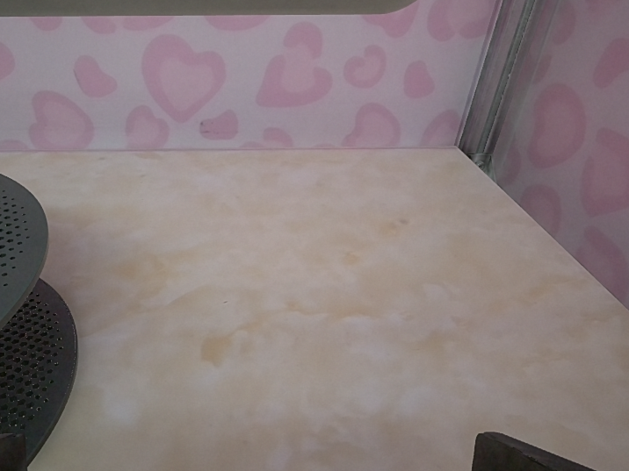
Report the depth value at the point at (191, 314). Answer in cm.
25.3 cm
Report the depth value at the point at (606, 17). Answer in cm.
38.7 cm
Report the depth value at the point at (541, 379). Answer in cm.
24.2 cm
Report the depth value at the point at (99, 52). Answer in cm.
40.5 cm
